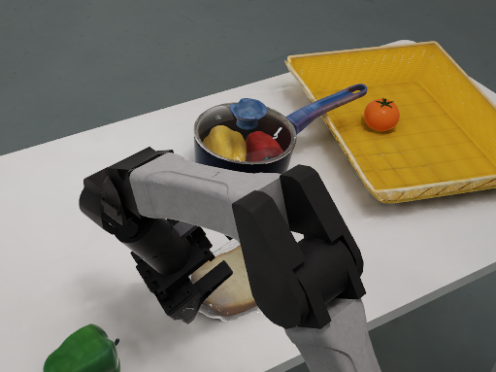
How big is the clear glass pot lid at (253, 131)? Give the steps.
True span ~ 17.3 cm
Edges: (193, 131), (295, 131)
Span in pixels = 295 - 193 = 102 px
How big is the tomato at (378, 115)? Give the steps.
True span ~ 6.4 cm
Edges: (365, 120), (398, 109)
Span in pixels = sqrt((398 - 365)**2 + (120 - 109)**2) = 35 px
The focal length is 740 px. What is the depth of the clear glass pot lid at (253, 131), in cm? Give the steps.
Distance from the camera = focal length * true span / span in pixels = 740 * 17.3 / 102 = 125.5 cm
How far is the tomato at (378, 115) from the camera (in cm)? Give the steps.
Distance from the camera = focal length * true span / span in pixels = 740 * 6.4 / 35 = 135.3 cm
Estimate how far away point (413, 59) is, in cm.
151.2
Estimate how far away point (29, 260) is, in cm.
111.8
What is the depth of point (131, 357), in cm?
99.2
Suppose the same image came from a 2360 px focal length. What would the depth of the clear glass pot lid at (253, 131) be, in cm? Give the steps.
Distance from the camera = focal length * true span / span in pixels = 2360 * 17.3 / 102 = 400.3 cm
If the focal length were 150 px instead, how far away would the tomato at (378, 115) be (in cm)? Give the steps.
Distance from the camera = focal length * true span / span in pixels = 150 * 6.4 / 35 = 27.4 cm
